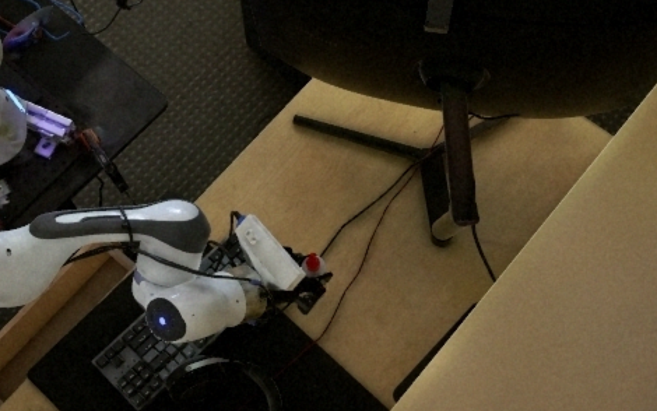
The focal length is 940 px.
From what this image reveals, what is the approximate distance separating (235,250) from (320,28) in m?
0.465

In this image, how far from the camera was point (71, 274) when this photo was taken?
6.085 feet

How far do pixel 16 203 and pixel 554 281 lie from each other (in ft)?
3.987

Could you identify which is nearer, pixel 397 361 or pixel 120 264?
pixel 397 361

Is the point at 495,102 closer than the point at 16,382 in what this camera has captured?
Yes

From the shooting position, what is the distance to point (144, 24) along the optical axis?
2.865 metres

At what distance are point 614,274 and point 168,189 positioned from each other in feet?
5.802

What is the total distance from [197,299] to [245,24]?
1.490 meters

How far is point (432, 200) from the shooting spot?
1803mm

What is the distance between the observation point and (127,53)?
282.7 centimetres

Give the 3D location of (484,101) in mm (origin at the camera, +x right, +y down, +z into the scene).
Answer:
(272, -182, 1646)

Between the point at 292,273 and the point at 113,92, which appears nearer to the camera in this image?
the point at 292,273

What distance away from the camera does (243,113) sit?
2.752 meters

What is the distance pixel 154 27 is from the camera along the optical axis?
2861 millimetres

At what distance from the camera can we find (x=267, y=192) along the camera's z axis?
6.023 feet

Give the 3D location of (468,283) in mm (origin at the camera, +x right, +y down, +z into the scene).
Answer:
(264, 146, 1768)

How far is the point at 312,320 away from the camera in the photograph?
1.740 metres
